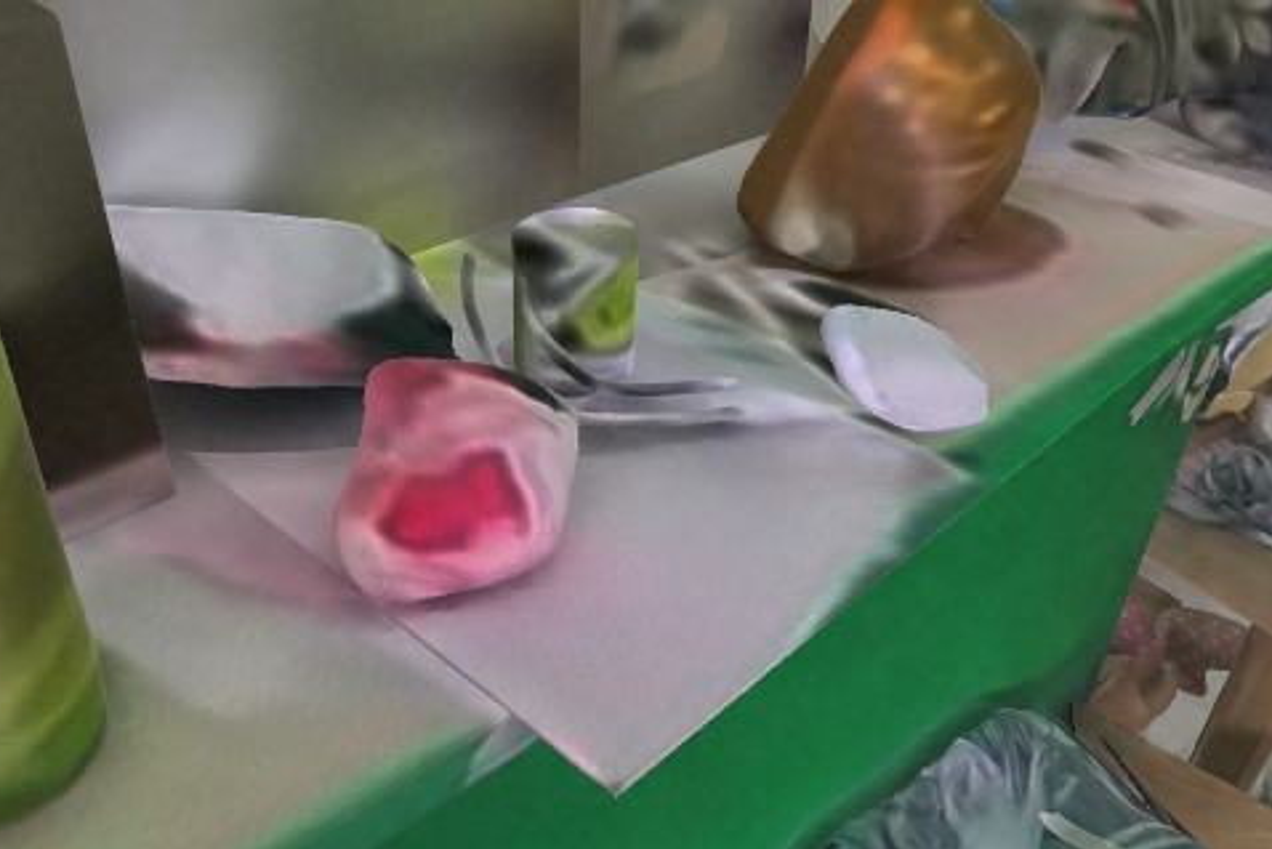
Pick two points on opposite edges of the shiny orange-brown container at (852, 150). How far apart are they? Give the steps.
Real size: about 10.2 cm
Edge pixels: (804, 79), (1002, 200)
Size in pixels = sqrt((1002 - 804)^2 + (200 - 79)^2) = 232 px
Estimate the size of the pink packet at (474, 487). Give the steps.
Real size: about 6.4 cm
Edge pixels: (351, 463), (566, 506)
Size in pixels = sqrt((566 - 351)^2 + (506 - 463)^2) = 219 px
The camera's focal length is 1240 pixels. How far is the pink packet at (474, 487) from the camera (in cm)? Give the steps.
Distance from the camera = focal length * real size / size in pixels = 1240 * 6.4 / 219 = 36.2 cm
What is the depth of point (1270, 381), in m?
1.022
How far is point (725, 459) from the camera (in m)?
0.406
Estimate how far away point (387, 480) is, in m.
0.347
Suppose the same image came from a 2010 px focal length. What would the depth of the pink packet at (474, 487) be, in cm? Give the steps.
Distance from the camera = focal length * real size / size in pixels = 2010 * 6.4 / 219 = 58.7 cm
